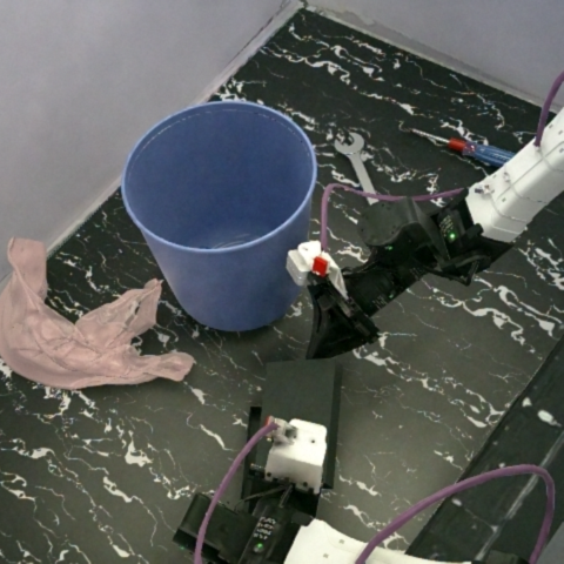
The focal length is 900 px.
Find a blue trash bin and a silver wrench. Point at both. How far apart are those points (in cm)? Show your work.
Blue trash bin: pixel (214, 207), depth ≈ 135.2 cm
Silver wrench: pixel (355, 153), depth ≈ 144.9 cm
Offset in the image plane ≈ 24.9 cm
Depth offset = 144.9 - 135.2 = 9.7 cm
Straight-line distance = sqrt(offset in the image plane^2 + depth offset^2) = sqrt(24.9^2 + 9.7^2) = 26.7 cm
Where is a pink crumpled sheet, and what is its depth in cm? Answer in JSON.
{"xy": [111, 326], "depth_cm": 128.2}
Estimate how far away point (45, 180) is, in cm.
139.3
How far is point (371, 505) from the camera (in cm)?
114.1
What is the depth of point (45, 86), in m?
1.293
